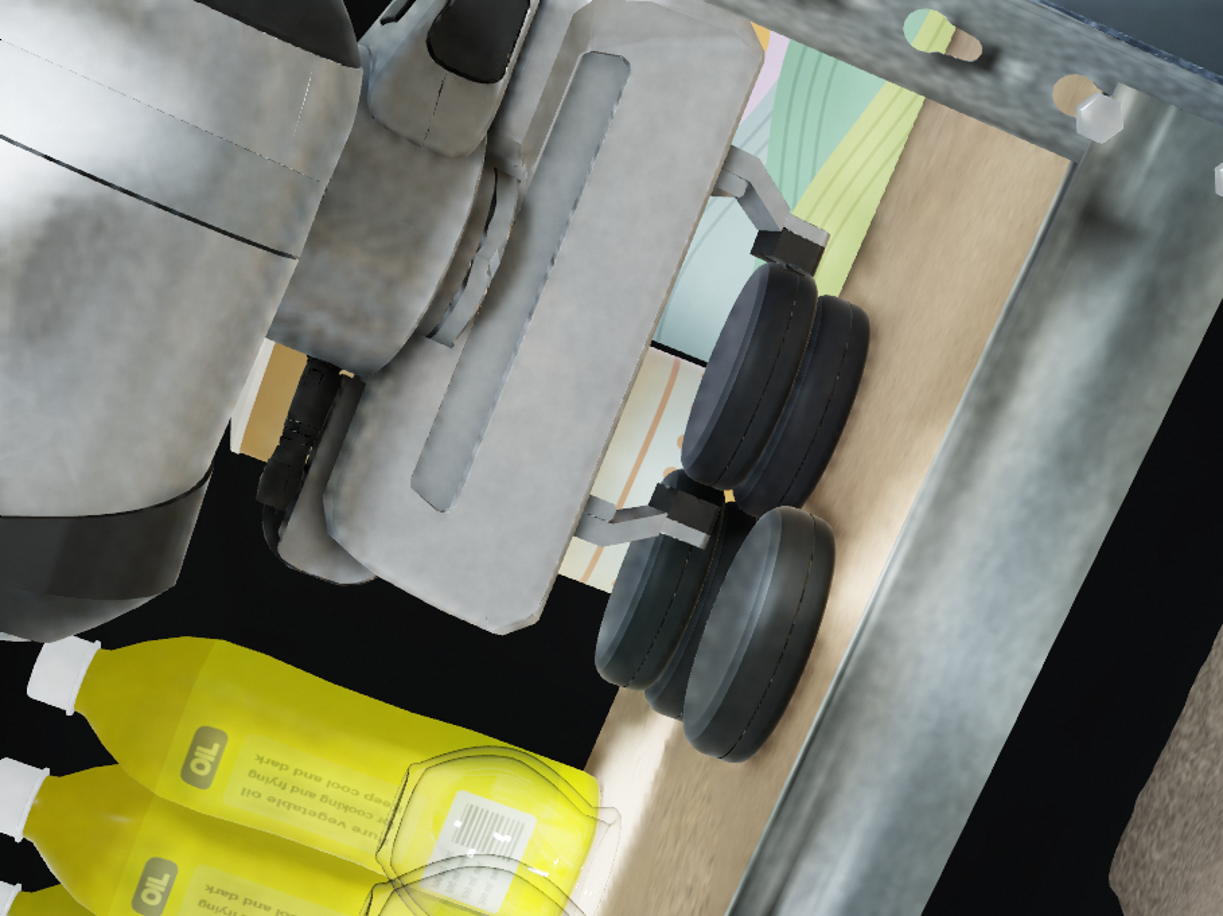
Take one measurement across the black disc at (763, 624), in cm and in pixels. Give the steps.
Actual span: about 7.7 cm
Opposite edges: (714, 757), (805, 512)
Span in pixels = sqrt((805 - 714)^2 + (757 - 512)^2) = 261 px
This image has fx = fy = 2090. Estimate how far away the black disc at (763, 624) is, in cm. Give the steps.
Depth = focal length * actual span / span in pixels = 2090 * 7.7 / 261 = 61.7 cm
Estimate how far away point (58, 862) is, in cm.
84.8
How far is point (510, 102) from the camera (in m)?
0.593
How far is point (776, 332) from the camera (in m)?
0.668
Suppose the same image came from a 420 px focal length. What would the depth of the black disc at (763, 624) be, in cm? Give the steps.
Depth = focal length * actual span / span in pixels = 420 * 7.7 / 261 = 12.4 cm
